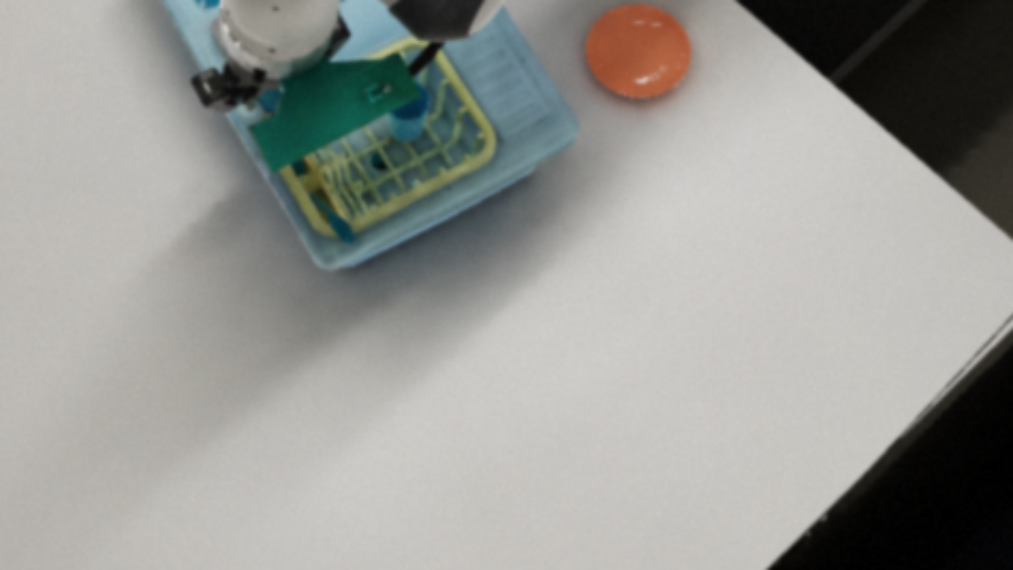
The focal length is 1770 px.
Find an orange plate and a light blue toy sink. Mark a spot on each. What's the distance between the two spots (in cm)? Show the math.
Orange plate: pixel (644, 67), depth ~ 168.5 cm
Light blue toy sink: pixel (499, 45), depth ~ 158.6 cm
Difference in the image plane ~ 14.7 cm
Depth difference = 168.5 - 158.6 = 9.9 cm
Straight-line distance = sqrt(difference in the image plane**2 + depth difference**2) = sqrt(14.7**2 + 9.9**2) = 17.7 cm
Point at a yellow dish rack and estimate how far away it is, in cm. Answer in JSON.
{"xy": [323, 227], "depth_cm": 152.6}
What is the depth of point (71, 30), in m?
1.717
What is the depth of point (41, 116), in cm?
168.7
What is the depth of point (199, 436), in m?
1.576
